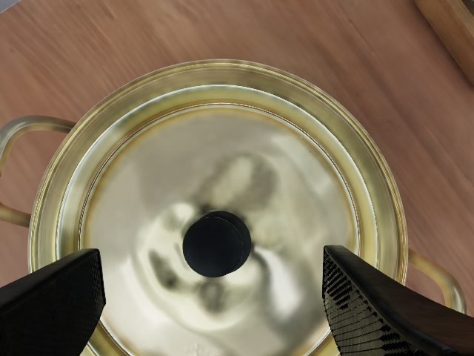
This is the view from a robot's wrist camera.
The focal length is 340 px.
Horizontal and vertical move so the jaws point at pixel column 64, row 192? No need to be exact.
About 0.07 metres left and 0.01 metres up.

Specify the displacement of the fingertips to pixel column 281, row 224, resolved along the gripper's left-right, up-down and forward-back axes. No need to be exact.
0.03 metres right, 0.00 metres up and 0.04 metres forward to reach pixel column 281, row 224.

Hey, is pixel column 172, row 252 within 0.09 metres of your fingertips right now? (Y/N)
Y

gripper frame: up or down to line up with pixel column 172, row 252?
To aim directly at pixel column 172, row 252, the end effector must shift, in its own frame, down.

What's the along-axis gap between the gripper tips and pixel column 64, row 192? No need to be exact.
Estimated 0.04 metres.

